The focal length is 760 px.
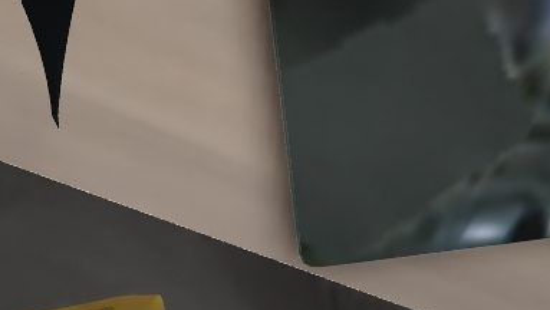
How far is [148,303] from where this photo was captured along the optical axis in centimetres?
9.4

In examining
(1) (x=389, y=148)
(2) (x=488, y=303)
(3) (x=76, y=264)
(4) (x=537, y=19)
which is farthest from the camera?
(3) (x=76, y=264)

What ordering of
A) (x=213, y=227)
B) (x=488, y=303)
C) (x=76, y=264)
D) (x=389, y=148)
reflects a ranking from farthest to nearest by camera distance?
(x=76, y=264) → (x=488, y=303) → (x=213, y=227) → (x=389, y=148)

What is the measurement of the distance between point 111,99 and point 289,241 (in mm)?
90

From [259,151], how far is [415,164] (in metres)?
0.057

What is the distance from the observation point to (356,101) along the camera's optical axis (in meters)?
0.253

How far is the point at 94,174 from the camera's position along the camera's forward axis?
0.277m

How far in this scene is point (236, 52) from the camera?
0.827 feet

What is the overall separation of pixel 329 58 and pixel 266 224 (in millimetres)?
81

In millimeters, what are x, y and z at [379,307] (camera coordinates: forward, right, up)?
(749, 104, -151)

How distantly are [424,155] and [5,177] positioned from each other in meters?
0.584

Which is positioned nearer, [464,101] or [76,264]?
[464,101]

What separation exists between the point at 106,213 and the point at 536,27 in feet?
1.994

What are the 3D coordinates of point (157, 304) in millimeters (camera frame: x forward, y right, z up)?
(98, -15, -19)

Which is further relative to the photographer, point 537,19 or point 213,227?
point 213,227

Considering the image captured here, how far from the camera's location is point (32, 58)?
0.250 meters

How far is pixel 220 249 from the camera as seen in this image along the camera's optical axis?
32.16 inches

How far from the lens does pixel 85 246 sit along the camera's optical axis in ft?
2.442

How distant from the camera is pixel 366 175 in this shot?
0.271m

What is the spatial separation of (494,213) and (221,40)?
12.3cm

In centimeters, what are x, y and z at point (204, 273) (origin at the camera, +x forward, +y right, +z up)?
(78.5, -7.1, -12.0)

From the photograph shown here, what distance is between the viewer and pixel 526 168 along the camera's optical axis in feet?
0.896

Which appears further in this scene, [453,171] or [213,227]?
[213,227]
